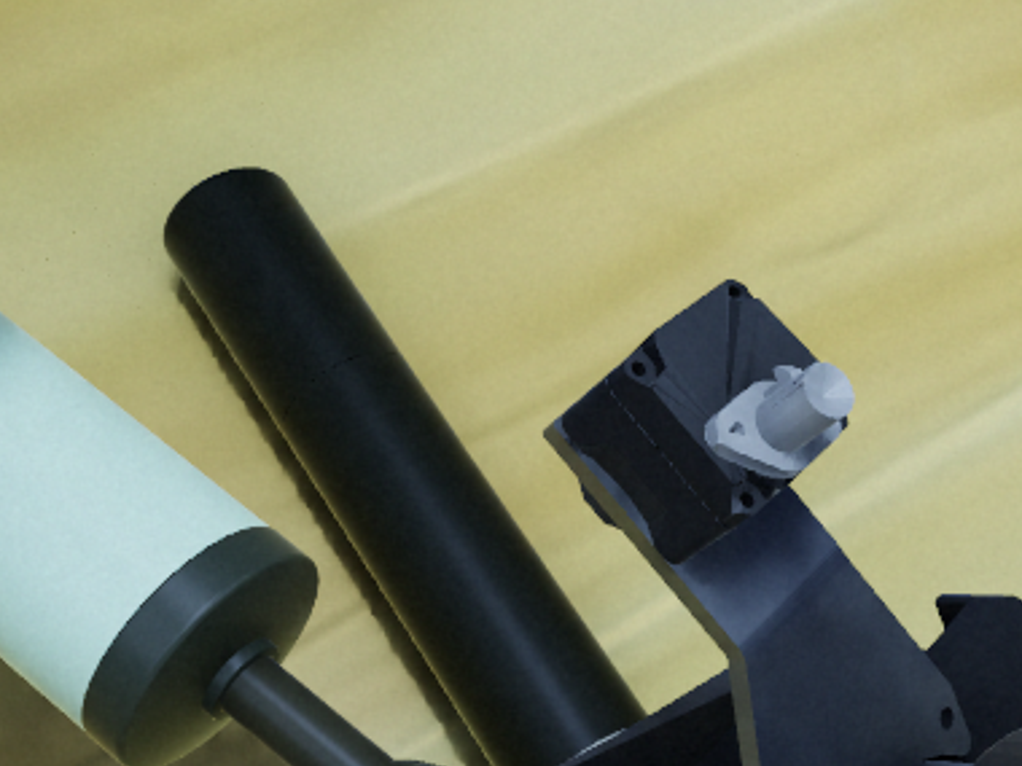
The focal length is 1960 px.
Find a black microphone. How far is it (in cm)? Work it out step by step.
Position in the image: (447, 530)
Opposite edges: (331, 510), (452, 430)
Size in pixels = √((452 − 331)² + (510 − 430)²) = 145 px
Physical size ≈ 3.4 cm
Distance = focal length × physical size / size in pixels = 1960 × 3.4 / 145 = 46.0 cm
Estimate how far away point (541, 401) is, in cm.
51.5
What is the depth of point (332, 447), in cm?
45.8
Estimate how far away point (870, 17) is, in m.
0.613
